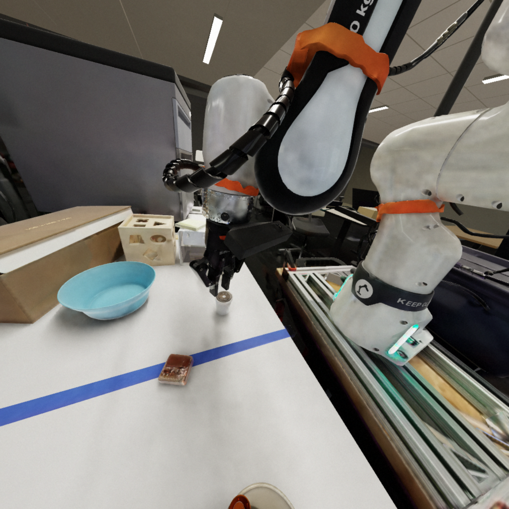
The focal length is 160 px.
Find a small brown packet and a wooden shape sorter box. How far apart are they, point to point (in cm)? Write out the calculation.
Small brown packet: at (171, 375), depth ≈ 27.9 cm
Wooden shape sorter box: at (138, 237), depth ≈ 62.1 cm
Offset across the image ≈ 41.1 cm
Depth offset = 62.1 - 27.9 = 34.2 cm
Total distance = √(offset across the image² + depth offset²) = √(41.1² + 34.2²) = 53.5 cm
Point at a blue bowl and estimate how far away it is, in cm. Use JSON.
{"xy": [104, 283], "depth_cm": 42.6}
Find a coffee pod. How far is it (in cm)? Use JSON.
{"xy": [222, 299], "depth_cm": 40.8}
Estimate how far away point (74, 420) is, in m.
0.23
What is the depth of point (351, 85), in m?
0.12
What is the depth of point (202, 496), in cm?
19.0
